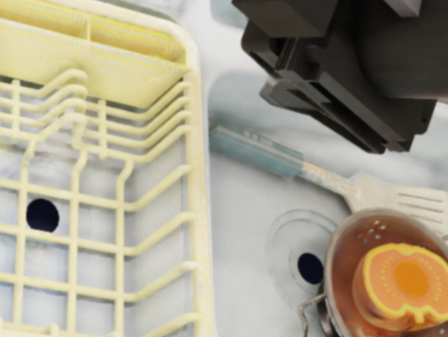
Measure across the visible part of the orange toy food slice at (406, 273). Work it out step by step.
Physical size ≈ 4.8 cm
Edge pixels: (406, 243), (406, 330)
Size in pixels = 330 - 243 = 87 px
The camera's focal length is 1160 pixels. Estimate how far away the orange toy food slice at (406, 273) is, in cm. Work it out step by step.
Depth = focal length · physical size / size in pixels = 1160 · 4.8 / 87 = 64.0 cm
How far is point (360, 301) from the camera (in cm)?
62.8
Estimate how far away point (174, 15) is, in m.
0.612
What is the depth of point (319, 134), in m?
0.696
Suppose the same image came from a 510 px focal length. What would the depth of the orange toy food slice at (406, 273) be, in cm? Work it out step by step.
Depth = focal length · physical size / size in pixels = 510 · 4.8 / 87 = 28.1 cm
